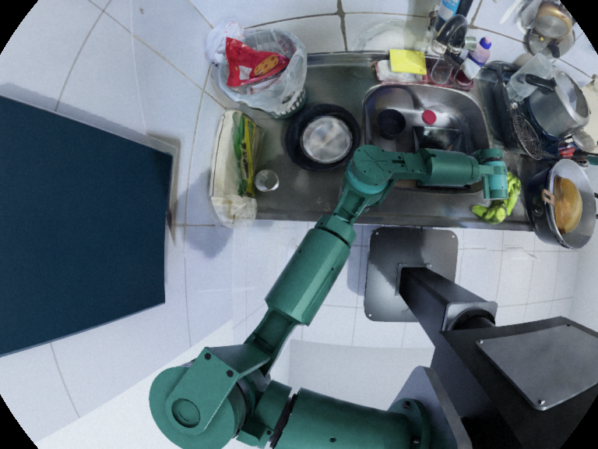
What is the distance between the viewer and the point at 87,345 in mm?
229

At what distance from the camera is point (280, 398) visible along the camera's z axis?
16.7 centimetres

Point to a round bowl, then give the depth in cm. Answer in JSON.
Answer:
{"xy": [322, 130], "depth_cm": 63.1}

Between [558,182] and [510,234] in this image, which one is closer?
[558,182]

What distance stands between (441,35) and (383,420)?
1.616ft

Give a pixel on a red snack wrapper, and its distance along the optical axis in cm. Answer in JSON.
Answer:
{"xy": [261, 61], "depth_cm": 55.6}

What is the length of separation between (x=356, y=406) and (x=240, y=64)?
736 mm

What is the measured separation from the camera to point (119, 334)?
0.982 feet

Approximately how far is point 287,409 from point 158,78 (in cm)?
56.4

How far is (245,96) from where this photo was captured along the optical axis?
487mm

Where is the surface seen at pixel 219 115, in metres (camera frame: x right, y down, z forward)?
(-0.227, -0.309, 0.600)

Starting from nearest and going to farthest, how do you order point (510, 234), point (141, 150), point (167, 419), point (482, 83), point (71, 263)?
1. point (167, 419)
2. point (71, 263)
3. point (141, 150)
4. point (482, 83)
5. point (510, 234)

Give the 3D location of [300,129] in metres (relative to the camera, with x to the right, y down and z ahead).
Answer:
(0.006, -0.271, 0.642)

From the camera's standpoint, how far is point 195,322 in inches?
20.85

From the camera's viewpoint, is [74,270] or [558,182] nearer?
[74,270]

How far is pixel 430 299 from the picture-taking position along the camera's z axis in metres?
0.596

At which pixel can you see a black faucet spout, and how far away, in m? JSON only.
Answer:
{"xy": [458, 21], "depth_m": 0.210}

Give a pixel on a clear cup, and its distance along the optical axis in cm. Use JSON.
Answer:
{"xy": [269, 177], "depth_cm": 66.7}

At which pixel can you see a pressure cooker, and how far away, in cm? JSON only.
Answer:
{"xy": [548, 125], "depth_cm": 38.9}

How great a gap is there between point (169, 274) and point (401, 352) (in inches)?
61.72

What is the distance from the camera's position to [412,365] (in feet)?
4.433

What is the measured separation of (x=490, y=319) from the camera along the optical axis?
1.309 ft
